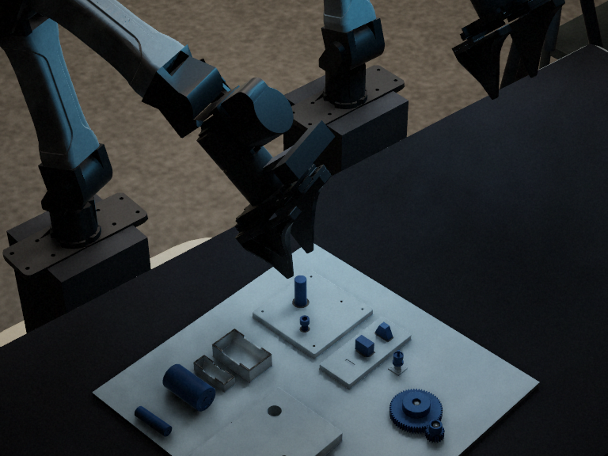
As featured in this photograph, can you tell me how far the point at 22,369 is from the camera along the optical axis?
1.657 m

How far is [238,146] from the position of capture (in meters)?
1.570

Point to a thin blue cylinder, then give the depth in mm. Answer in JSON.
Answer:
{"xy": [151, 421], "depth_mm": 1565}

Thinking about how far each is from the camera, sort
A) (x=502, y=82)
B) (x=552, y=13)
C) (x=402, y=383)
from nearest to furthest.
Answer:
1. (x=402, y=383)
2. (x=552, y=13)
3. (x=502, y=82)

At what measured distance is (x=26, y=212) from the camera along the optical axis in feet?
10.592

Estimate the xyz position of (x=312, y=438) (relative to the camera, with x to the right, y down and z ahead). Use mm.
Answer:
(10, 243, 1542)

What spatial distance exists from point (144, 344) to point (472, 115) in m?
0.672

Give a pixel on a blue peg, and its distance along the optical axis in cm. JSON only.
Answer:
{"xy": [300, 279], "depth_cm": 169.6}

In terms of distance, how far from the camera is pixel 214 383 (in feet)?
5.325

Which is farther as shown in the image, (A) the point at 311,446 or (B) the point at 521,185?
(B) the point at 521,185

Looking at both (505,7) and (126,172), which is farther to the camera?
(126,172)

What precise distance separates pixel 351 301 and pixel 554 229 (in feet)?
1.071

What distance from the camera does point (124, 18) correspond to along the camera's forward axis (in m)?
1.565

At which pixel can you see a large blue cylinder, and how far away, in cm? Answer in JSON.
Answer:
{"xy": [188, 386], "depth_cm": 158.3}

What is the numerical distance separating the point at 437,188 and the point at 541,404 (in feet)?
1.405

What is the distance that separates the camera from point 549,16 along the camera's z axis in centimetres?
173.4

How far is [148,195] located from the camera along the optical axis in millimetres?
3276

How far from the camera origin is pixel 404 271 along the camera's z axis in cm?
179.0

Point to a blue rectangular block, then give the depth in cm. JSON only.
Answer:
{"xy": [367, 348], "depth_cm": 163.8}

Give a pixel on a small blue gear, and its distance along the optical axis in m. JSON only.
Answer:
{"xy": [437, 435], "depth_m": 1.549}

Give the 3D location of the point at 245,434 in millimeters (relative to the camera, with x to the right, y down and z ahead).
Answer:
(-67, 238, 1548)

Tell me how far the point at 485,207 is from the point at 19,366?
681 millimetres
